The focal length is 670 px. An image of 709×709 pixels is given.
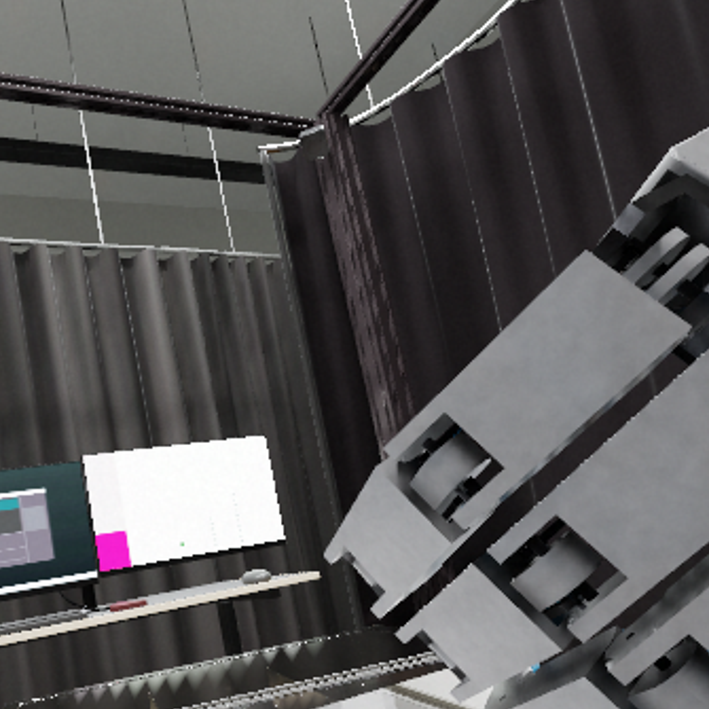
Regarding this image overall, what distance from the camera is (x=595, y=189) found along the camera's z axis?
1.832 m

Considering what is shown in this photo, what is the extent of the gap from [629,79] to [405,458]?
5.776 ft

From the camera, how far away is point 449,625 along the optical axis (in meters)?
0.182

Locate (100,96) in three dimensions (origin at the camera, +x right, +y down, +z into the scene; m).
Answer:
(-0.646, -0.604, 1.635)

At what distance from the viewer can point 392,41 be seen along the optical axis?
177.6 cm

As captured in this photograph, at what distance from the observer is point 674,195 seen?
0.169 m

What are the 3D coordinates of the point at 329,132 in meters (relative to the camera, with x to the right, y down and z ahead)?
(-0.116, -0.558, 1.926)

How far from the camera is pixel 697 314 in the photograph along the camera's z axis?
0.160 m

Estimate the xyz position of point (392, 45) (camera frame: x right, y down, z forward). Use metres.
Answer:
(0.040, -0.706, 1.805)

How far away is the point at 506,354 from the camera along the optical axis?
16.3cm

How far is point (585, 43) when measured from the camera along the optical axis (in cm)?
180.8

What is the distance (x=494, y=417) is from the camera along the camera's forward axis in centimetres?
16.1

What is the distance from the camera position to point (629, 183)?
5.572 feet
